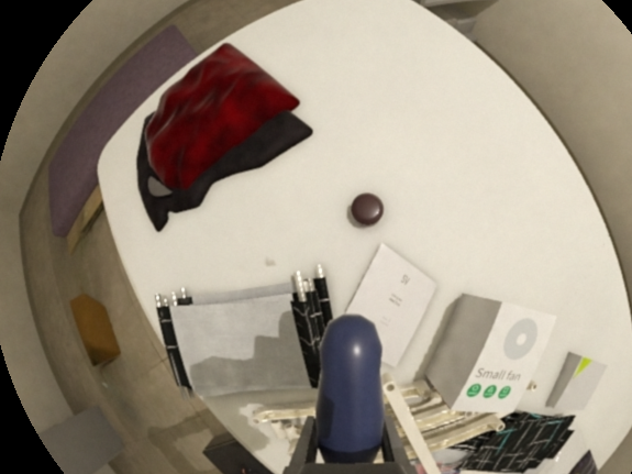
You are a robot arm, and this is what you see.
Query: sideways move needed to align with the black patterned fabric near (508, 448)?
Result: Right: 29.7 cm.
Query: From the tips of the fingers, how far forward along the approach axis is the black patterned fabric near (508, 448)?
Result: 18.0 cm.
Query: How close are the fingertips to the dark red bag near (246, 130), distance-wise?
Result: 38.8 cm.
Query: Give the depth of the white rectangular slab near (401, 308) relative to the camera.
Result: 32.5 cm.
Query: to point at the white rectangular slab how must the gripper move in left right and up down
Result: Right: 7.3 cm; up: 3.0 cm.
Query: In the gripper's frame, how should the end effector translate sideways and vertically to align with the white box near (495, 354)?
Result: Right: 16.4 cm; down: 1.2 cm.
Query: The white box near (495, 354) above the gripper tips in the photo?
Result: Yes.
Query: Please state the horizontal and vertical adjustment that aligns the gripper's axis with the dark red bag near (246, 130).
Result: Left: 15.5 cm; up: 29.3 cm.
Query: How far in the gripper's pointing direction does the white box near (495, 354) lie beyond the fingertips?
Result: 11.1 cm.
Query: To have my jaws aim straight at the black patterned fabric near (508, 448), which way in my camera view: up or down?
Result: Down.
